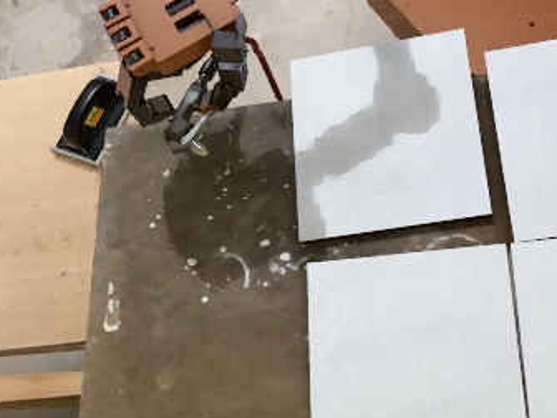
Question: Range to the white panel located at (x=411, y=171)? [meters] Format: JSON
Answer: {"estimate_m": 1.3}

Question: Determine whether the white panel located at (x=411, y=171) is narrower than 0.4 m. Format: JSON
Answer: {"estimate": true}

